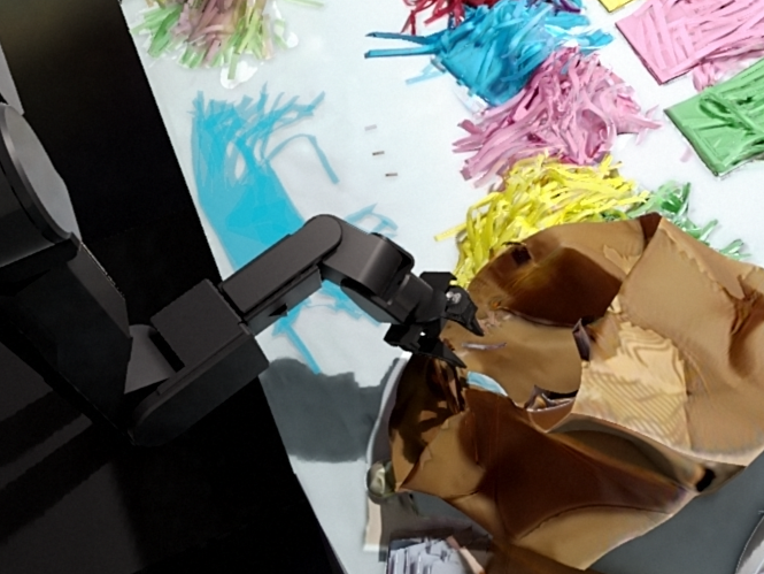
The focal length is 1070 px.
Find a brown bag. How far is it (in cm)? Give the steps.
Location: (699, 379)
Endpoints: (520, 547), (684, 231)
Size in the image = √((684 − 520)² + (547 − 231)²) = 356 px
Actual size ≈ 41.7 cm
Depth = focal length × actual size ÷ size in the image = 1070 × 41.7 ÷ 356 = 125.3 cm
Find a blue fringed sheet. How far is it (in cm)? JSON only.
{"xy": [262, 211], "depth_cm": 147.1}
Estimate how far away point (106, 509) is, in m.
1.813
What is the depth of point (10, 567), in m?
1.775
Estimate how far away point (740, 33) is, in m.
1.567
